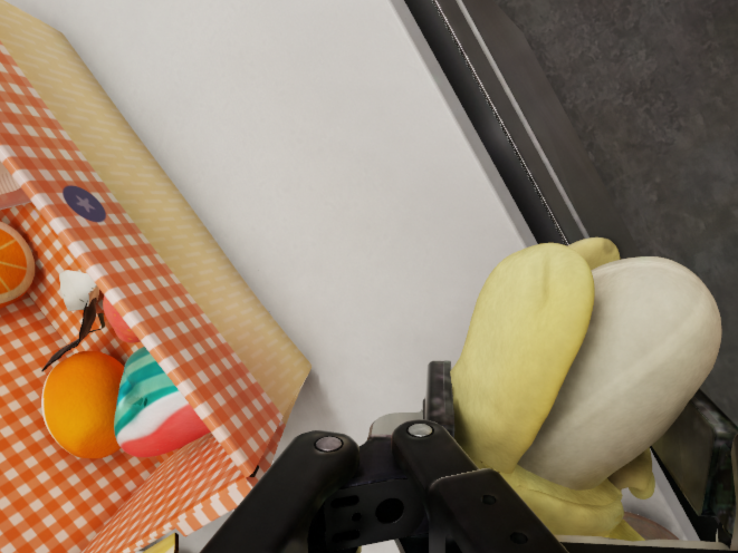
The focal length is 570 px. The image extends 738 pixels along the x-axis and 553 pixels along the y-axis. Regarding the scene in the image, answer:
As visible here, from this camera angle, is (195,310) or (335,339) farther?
(335,339)

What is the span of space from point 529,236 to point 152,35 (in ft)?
0.686

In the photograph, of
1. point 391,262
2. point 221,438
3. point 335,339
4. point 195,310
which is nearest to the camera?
point 221,438

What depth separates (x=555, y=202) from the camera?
32.8 centimetres

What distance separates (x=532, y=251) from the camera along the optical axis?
0.129 m

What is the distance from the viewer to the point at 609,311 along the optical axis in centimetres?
12.6

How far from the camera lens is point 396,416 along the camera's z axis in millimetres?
133

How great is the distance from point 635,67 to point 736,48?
0.148 meters

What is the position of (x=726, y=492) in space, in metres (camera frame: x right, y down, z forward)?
(0.074, 0.045, 0.115)

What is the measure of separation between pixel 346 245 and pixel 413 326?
5.1 centimetres

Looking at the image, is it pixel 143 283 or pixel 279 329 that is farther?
pixel 279 329

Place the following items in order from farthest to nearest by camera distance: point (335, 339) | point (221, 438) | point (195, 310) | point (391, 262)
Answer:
point (335, 339) → point (391, 262) → point (195, 310) → point (221, 438)

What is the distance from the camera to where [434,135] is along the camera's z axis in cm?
25.2

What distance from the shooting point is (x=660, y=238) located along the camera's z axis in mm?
1020

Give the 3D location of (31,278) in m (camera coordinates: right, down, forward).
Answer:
(-0.199, 0.001, 0.346)

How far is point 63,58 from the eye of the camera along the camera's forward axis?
28.9 cm

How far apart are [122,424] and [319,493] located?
23.2 centimetres

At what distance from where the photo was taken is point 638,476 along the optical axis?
0.149 meters

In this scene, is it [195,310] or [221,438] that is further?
[195,310]

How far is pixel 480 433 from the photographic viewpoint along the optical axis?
129 mm

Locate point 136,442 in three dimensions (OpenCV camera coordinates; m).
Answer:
(-0.118, 0.085, 0.295)

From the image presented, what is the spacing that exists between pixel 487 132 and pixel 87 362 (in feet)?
0.816

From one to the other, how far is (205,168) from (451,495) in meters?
0.247
